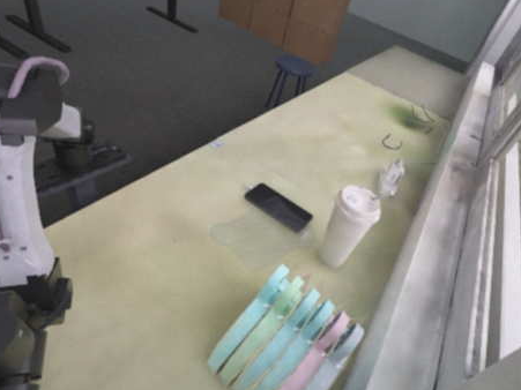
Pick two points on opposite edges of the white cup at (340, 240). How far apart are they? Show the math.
Physical size ≈ 6.7 cm
Edge pixels: (324, 233), (354, 247)
Apparent size = √((354 - 324)² + (247 - 233)²) = 33 px
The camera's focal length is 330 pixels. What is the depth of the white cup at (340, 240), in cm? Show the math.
Depth = focal length · physical size / apparent size = 330 · 6.7 / 33 = 67.0 cm
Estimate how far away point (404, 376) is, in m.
0.438
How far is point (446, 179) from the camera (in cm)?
85.3
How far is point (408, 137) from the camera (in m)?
1.309
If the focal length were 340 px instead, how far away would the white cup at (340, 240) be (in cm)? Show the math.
Depth = focal length · physical size / apparent size = 340 · 6.7 / 33 = 69.0 cm
